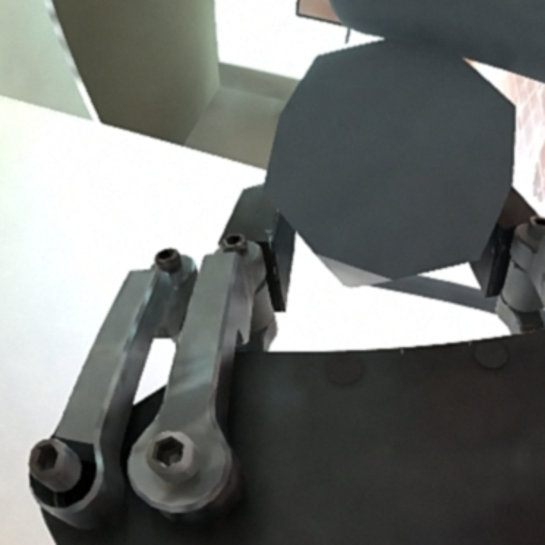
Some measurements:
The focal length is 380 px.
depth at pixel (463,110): 6.0 centimetres
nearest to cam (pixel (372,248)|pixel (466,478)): pixel (466,478)
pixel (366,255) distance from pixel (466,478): 4.3 centimetres
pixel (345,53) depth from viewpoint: 6.7 centimetres
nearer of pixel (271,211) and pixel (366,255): pixel (366,255)
